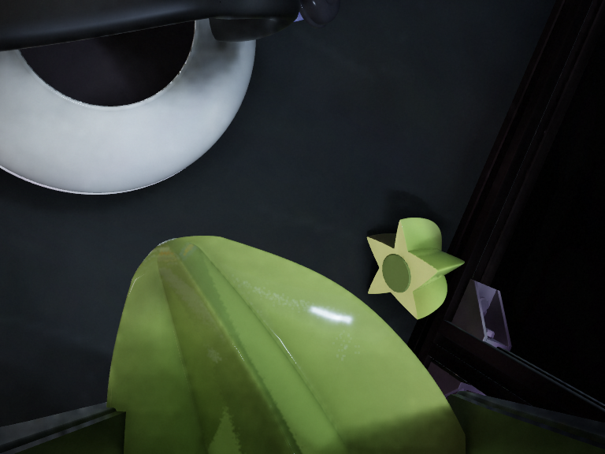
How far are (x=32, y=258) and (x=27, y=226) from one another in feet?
0.044

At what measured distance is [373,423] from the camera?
77 millimetres

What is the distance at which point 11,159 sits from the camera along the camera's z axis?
207 mm

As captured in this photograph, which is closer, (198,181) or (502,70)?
(198,181)

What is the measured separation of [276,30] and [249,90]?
0.092 metres

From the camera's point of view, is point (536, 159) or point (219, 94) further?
point (536, 159)

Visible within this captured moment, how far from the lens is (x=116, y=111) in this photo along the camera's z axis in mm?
191

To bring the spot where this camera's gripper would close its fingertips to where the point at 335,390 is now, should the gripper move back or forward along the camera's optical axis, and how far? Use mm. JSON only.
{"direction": "back", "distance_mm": 19}

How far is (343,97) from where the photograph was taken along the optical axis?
291 mm

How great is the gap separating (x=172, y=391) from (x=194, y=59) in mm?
146

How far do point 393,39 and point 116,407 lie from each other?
25.8cm

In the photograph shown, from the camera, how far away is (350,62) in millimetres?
289

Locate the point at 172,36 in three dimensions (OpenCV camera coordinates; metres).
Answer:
(-0.053, -0.078, 0.255)

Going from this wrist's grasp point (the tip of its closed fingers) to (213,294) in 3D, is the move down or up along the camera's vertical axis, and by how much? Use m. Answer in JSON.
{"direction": "up", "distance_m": 0.021}

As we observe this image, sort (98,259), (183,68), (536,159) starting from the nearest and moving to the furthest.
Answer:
(183,68) < (98,259) < (536,159)

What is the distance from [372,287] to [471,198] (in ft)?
0.239

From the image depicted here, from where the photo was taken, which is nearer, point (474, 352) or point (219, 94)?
point (219, 94)

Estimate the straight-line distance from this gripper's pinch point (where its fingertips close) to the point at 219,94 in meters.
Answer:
0.143

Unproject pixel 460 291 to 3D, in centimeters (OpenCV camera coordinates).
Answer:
(8.0, 3.3, 31.5)

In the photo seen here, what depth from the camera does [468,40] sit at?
1.017ft

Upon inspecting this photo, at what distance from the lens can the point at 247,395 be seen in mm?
64

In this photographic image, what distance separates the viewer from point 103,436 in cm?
6.4

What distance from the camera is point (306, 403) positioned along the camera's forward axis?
0.234 feet

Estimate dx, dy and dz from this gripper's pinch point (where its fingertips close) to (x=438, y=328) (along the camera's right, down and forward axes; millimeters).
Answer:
(69, 22, 220)

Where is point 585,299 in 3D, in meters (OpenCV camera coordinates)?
(0.126, 0.032, 0.276)

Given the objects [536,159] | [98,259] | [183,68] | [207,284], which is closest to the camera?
[207,284]

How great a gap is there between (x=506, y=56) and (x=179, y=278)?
0.292m
